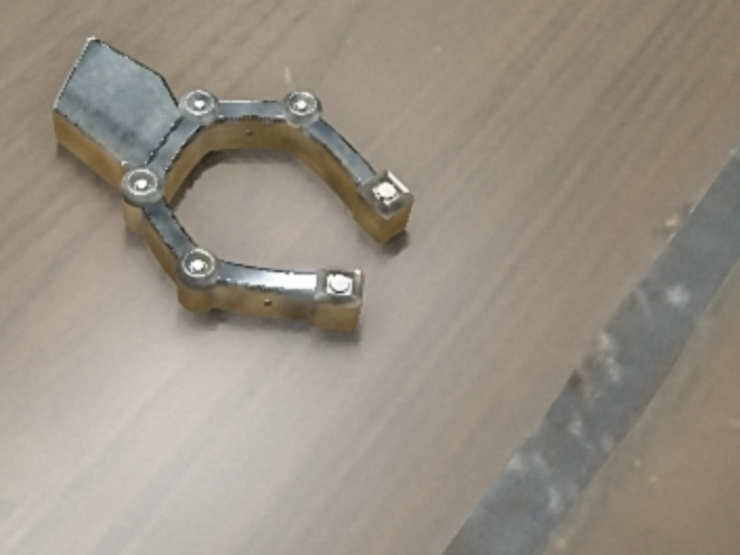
Q: Need to know how much deeper pixel [432, 210] is than pixel [525, 522]. No need to be exact.
A: The range offset of pixel [432, 210] beyond pixel [525, 522] is 0.04 metres.
Q: Tell me the distance between pixel [277, 315] and pixel [678, 340]. No need to be exact.
A: The distance of pixel [277, 315] from pixel [678, 340] is about 0.09 metres.
Q: Estimate how far from the lens pixel [678, 340] is. No need to be exact.
A: Pixel [678, 340] appears at a camera distance of 0.27 metres.
